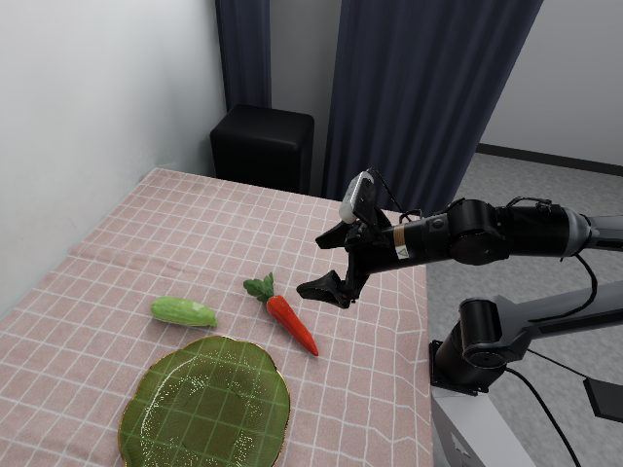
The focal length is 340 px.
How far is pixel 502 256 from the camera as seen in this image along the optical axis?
1.268ft

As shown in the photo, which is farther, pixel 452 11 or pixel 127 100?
pixel 452 11

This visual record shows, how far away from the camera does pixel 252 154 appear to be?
1.173 metres

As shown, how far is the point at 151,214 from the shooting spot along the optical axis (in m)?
0.871

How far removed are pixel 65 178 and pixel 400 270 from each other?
760mm

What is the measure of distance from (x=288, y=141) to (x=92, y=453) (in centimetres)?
93.1

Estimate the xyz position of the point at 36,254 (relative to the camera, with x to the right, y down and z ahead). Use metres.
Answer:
(-0.557, 0.042, 0.691)

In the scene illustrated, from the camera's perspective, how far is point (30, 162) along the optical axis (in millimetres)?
641

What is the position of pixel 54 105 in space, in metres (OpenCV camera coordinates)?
(-0.502, -0.251, 0.667)

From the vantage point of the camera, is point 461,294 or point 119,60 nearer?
point 119,60

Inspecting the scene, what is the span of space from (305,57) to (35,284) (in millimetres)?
1193

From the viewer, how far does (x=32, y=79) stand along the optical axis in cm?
61.4

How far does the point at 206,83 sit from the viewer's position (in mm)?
1244

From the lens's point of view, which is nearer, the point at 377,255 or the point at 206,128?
the point at 377,255

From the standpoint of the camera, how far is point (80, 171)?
29.88 inches

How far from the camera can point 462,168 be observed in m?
1.346

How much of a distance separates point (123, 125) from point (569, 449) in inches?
45.61

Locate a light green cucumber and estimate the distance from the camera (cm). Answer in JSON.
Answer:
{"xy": [189, 309], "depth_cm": 63.1}
